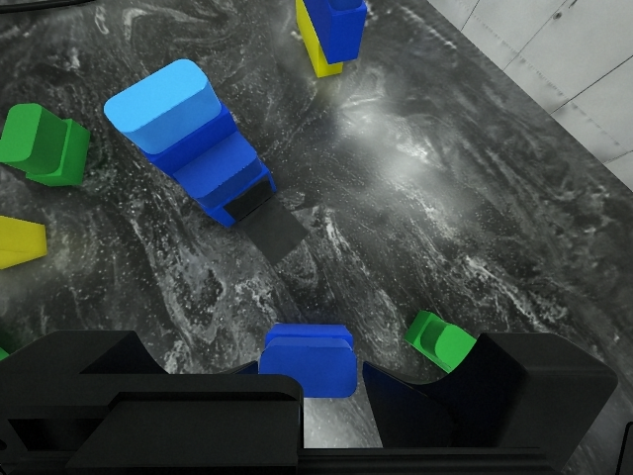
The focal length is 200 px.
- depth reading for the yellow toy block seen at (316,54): 226 millimetres
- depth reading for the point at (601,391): 40 millimetres
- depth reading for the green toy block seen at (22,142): 172 millimetres
